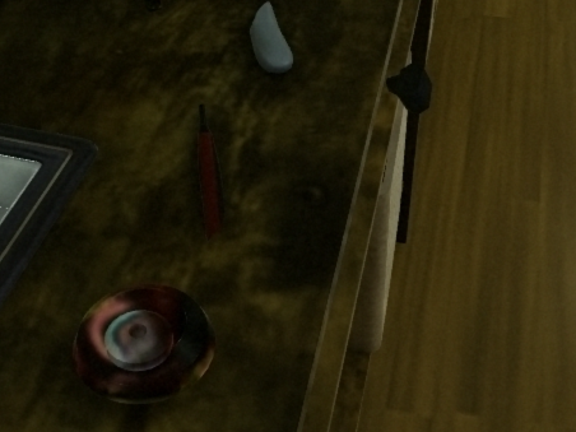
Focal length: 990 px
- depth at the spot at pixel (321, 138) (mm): 431
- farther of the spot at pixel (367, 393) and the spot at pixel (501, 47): spot at pixel (501, 47)
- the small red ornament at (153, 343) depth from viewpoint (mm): 313
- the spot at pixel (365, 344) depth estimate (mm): 1135
